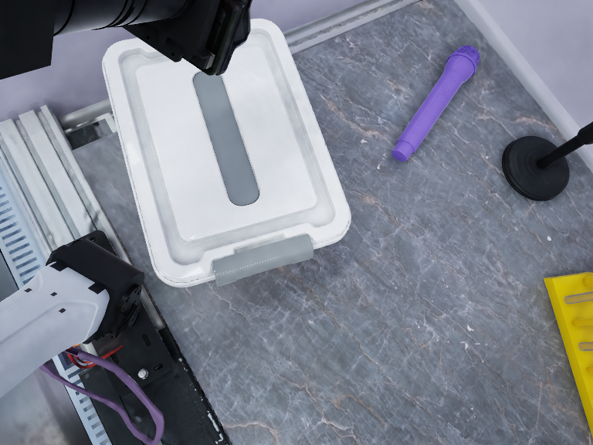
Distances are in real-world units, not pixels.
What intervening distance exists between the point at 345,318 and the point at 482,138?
14.94 inches

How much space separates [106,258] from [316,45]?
0.514 metres

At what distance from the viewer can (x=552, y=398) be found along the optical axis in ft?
1.982

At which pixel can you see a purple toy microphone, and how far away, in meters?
(422, 119), 0.666 meters

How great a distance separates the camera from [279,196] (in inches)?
18.27

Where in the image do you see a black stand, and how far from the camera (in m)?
(547, 161), 0.670 m

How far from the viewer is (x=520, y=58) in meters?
0.783

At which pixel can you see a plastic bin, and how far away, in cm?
(244, 259), 43.9 cm

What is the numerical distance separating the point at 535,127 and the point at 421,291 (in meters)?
0.363

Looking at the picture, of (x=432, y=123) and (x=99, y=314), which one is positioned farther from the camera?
(x=432, y=123)

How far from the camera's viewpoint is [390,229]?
2.108 feet

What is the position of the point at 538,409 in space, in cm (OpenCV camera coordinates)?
(33.1, 25.6, 59.6)

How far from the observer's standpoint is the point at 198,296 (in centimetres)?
57.3

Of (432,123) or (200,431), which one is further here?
(432,123)

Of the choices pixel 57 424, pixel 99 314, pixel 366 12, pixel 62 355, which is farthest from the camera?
pixel 366 12

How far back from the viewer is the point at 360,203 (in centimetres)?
64.7

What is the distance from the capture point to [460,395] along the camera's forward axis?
0.586 m

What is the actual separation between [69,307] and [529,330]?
1.949 ft

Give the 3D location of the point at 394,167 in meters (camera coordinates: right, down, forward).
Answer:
(0.152, -0.085, 0.674)

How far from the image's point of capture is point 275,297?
58.8cm
